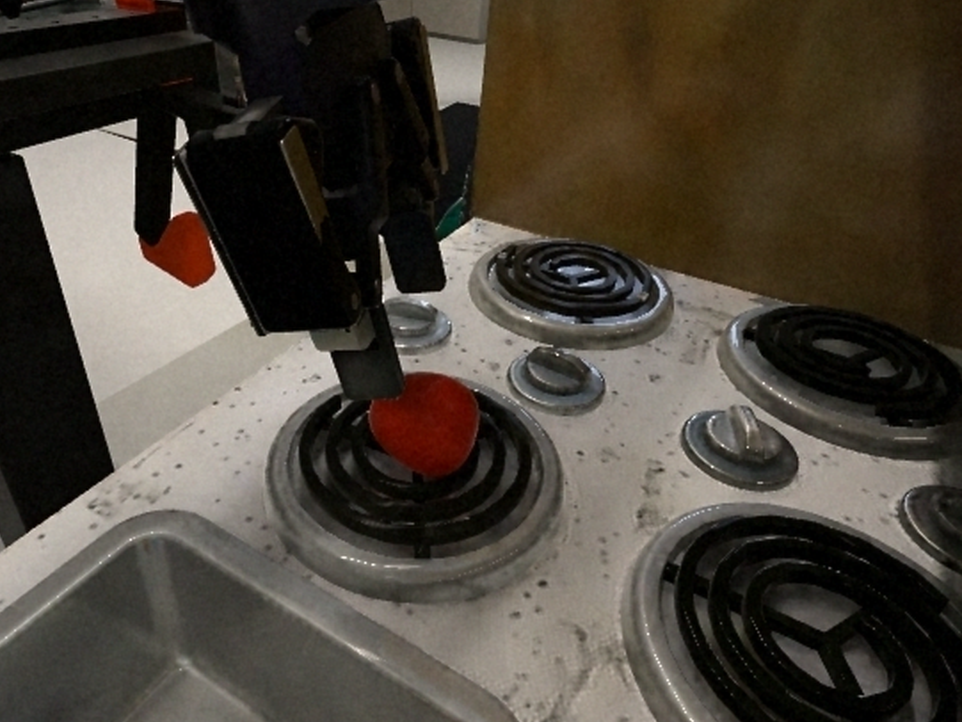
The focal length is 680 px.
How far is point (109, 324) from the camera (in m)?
1.43
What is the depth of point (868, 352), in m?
0.39
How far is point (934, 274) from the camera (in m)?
0.41
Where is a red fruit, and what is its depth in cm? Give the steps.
Location: (447, 418)
Edge pixels: (392, 456), (463, 385)
Apparent size = √((463 − 392)² + (456 − 385)²) = 100 px
Actual size ≈ 4.3 cm
Distance = focal length × actual size ÷ apparent size = 680 × 4.3 ÷ 100 = 29.2 cm
